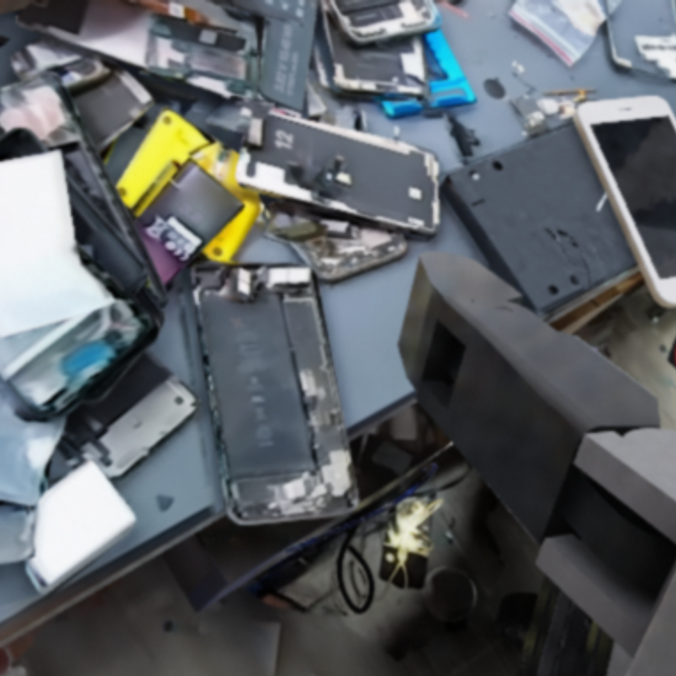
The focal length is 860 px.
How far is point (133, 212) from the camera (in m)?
0.50
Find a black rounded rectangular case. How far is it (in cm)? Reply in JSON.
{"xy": [29, 362], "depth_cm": 43.2}
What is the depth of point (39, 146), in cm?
47.3
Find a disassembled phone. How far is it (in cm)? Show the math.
Pixel: (394, 183)
Edge pixels: (241, 146), (438, 195)
Span in pixels = √((438 − 241)² + (195 − 146)²) = 203 px
Real span ≈ 13.3 cm
Depth = focal length × real span / span in pixels = 860 × 13.3 / 203 = 56.3 cm
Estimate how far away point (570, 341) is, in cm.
27.1
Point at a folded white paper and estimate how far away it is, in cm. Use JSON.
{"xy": [0, 288], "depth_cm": 43.2}
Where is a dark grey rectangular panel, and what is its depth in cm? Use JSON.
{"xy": [561, 238], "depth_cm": 56.2}
